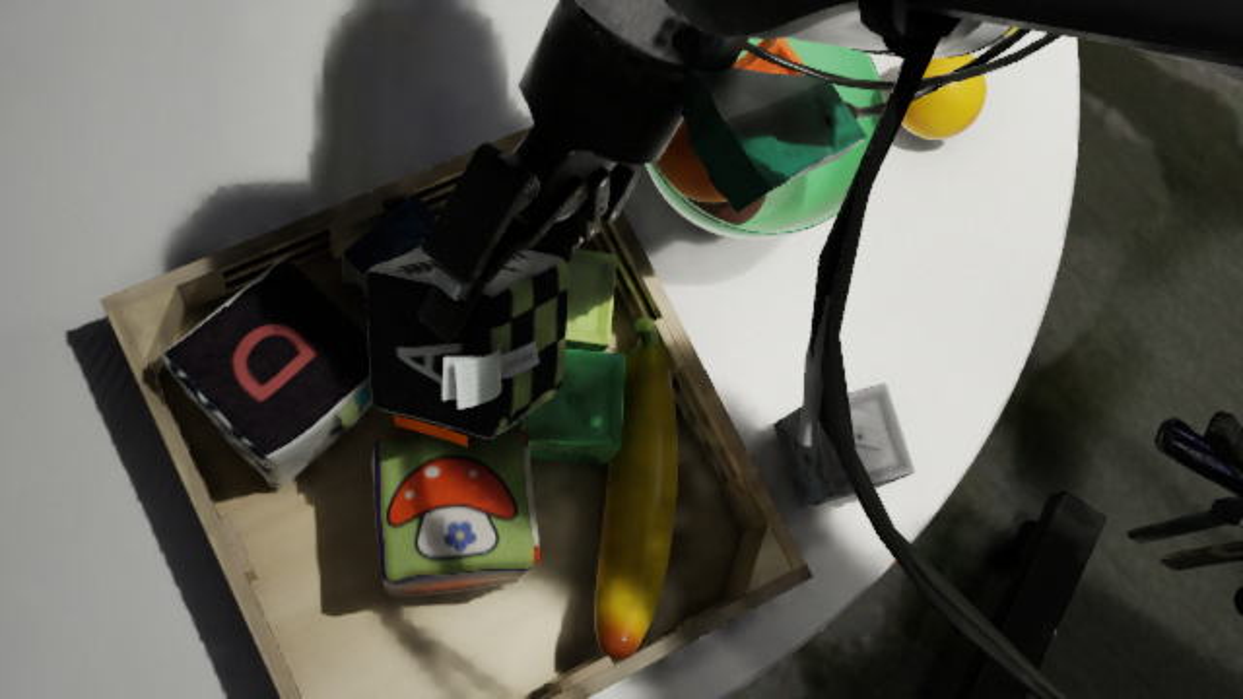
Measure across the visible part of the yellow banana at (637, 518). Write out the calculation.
Real size: about 17.9 cm
Edge pixels: (623, 659), (657, 335)
Apparent size = sqrt((657 - 623)^2 + (659 - 335)^2) = 326 px
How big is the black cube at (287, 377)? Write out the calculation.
Real size: about 9.5 cm
Edge pixels: (223, 305), (339, 436)
Apparent size = sqrt((339 - 223)^2 + (436 - 305)^2) = 175 px
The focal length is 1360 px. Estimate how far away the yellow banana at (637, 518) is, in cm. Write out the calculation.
Distance = focal length * real size / apparent size = 1360 * 17.9 / 326 = 74.7 cm
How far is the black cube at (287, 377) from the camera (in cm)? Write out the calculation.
Distance = focal length * real size / apparent size = 1360 * 9.5 / 175 = 73.8 cm
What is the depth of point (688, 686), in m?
0.780
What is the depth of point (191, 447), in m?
0.753
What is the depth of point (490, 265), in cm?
62.0
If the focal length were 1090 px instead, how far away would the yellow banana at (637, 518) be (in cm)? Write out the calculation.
Distance = focal length * real size / apparent size = 1090 * 17.9 / 326 = 59.8 cm
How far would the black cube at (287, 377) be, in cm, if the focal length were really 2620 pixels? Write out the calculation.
Distance = focal length * real size / apparent size = 2620 * 9.5 / 175 = 142.2 cm
